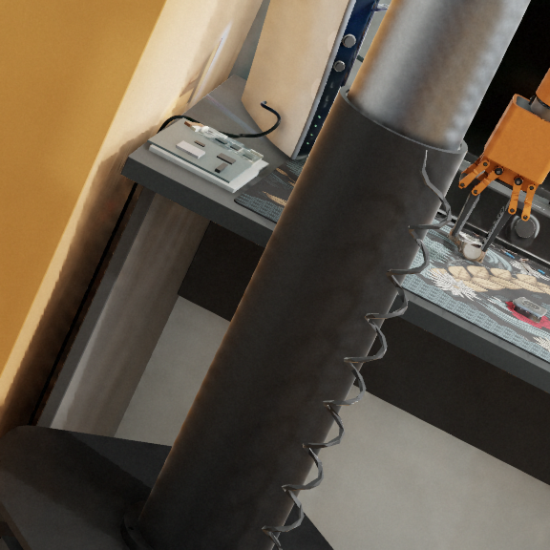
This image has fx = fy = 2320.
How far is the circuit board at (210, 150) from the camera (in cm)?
298.3
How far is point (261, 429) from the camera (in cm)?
260.4
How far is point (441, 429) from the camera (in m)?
3.443
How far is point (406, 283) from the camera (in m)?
2.870
